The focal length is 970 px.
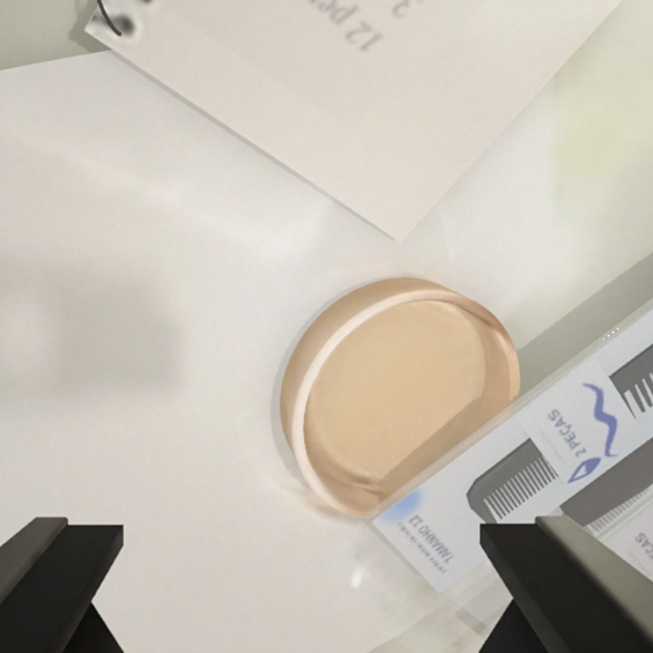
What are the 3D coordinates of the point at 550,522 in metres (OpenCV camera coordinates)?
(0.029, 0.025, 0.127)

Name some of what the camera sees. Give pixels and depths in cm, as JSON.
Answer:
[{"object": "white spiral notepad", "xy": [242, 10], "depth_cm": 25.1}]

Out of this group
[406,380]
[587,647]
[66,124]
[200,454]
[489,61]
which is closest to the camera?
[587,647]

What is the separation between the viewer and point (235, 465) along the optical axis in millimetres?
310

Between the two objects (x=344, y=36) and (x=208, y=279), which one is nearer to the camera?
(x=344, y=36)

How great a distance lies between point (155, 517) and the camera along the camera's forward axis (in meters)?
0.294

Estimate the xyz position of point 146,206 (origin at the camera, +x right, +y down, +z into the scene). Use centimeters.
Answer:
(-5.1, -3.4, 27.1)

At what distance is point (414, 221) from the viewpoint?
11.88 inches

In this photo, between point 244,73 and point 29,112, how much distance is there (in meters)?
0.058

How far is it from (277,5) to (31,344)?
11.3cm

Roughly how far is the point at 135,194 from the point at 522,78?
118mm

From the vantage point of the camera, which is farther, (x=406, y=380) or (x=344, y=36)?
(x=406, y=380)

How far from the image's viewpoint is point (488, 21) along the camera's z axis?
0.897 ft

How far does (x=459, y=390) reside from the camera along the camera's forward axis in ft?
1.089

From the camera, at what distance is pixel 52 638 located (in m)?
0.089

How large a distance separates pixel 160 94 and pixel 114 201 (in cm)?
3.2

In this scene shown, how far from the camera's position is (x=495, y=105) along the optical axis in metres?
0.288

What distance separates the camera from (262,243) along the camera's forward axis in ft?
0.960
